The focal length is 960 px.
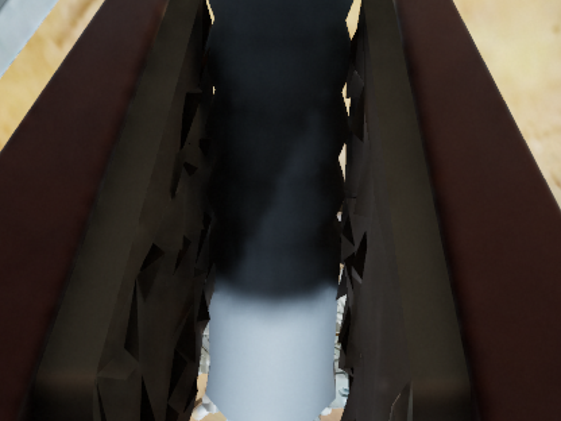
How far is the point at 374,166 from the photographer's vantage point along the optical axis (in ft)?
0.15

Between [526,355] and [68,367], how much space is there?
1.5 cm

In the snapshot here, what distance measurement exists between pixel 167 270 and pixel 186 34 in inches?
0.66

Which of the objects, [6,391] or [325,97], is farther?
[325,97]

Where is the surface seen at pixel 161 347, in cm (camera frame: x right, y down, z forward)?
(-0.5, 0.6, 4.4)

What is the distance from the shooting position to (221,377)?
7.3cm

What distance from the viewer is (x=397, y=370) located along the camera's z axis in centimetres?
3.4

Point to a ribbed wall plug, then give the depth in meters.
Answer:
(269, 293), 0.066 meters

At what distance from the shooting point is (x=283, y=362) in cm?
6.9

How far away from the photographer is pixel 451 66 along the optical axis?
0.169ft

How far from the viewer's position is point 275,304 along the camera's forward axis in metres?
0.07

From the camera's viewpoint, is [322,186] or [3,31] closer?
[322,186]

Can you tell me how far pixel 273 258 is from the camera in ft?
0.21

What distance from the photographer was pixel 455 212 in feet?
0.13

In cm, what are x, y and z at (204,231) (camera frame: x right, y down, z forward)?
(-0.5, 0.1, 6.2)

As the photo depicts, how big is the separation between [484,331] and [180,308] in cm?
2.3

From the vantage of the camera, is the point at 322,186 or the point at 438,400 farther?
the point at 322,186
